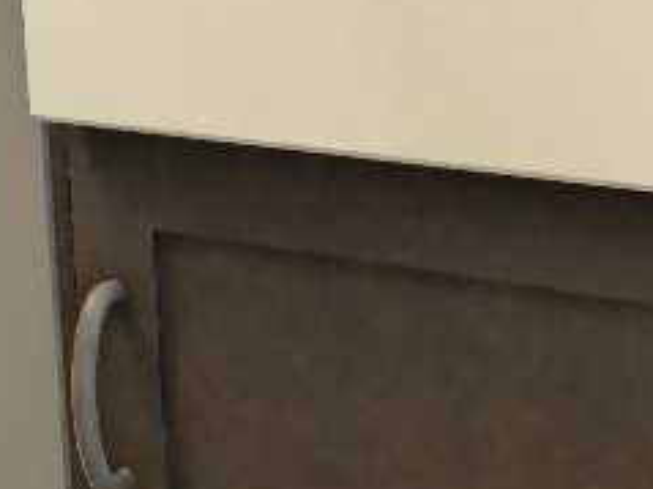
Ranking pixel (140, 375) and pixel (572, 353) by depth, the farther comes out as pixel (140, 375).
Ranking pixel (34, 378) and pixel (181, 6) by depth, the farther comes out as pixel (34, 378).
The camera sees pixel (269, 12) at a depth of 53.4 centimeters.
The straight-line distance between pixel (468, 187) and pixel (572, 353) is 5.9 centimeters.
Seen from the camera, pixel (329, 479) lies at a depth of 59.4 centimeters.
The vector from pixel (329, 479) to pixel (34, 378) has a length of 12.8 centimeters.
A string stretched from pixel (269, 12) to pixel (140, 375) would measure 15.4 centimeters.
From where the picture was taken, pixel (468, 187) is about 53.5 centimeters away.
